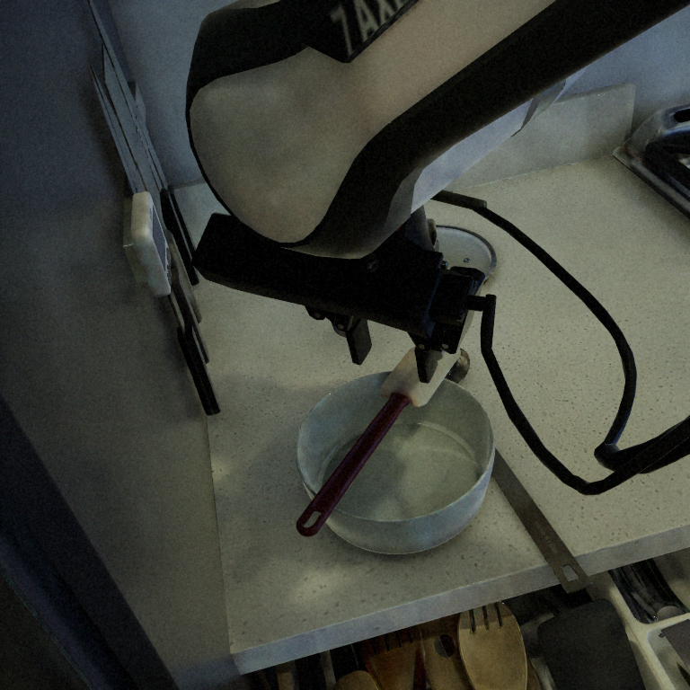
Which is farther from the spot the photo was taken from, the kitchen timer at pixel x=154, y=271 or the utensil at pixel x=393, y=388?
The utensil.
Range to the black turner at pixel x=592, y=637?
About 65.7 centimetres.
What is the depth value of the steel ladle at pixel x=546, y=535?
About 62.5 centimetres.
